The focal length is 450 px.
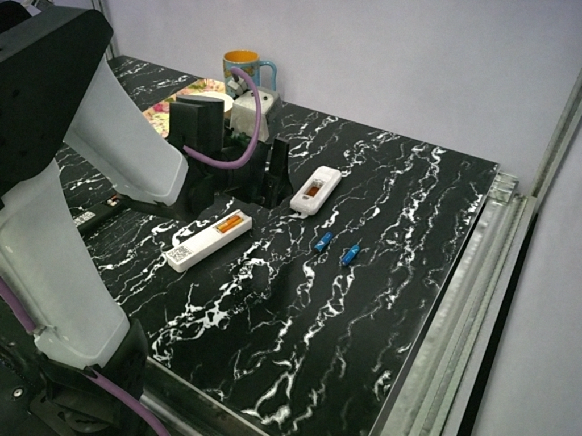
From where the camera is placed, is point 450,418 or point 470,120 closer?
point 450,418

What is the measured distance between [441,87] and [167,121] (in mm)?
603

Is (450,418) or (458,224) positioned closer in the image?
(450,418)

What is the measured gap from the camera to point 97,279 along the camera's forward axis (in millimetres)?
365

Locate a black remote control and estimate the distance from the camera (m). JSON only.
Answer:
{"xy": [92, 218], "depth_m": 0.748}

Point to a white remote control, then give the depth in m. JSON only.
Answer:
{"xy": [183, 259], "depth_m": 0.668}

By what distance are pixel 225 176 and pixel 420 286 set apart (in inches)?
12.86

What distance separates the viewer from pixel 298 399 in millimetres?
524

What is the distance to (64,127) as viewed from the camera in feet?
0.89

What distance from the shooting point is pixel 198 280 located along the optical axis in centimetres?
66.5

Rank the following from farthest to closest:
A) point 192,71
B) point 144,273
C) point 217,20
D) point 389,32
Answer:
point 192,71 → point 217,20 → point 389,32 → point 144,273

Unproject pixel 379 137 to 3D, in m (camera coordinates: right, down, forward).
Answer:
(0.196, -0.177, 0.989)

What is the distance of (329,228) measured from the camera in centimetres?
75.6

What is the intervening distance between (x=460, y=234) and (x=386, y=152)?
0.877 ft

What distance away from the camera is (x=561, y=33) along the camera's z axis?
30.09 inches

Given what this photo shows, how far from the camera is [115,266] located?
685 mm

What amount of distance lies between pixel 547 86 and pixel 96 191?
2.783 ft

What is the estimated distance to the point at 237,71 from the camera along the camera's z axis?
524mm

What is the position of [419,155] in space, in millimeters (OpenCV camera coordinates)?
(266, -129, 933)
